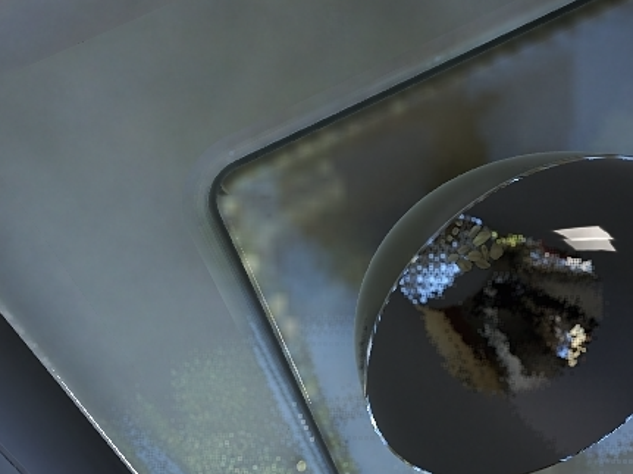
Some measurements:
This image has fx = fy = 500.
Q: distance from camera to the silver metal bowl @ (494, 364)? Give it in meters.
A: 0.222 meters
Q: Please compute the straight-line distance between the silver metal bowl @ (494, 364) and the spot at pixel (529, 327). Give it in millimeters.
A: 22 millimeters
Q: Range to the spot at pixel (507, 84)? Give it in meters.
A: 0.199 meters
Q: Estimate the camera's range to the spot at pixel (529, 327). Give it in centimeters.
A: 22.3 centimeters
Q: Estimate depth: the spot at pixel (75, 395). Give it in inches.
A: 7.5 inches
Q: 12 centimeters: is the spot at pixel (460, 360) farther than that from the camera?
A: yes
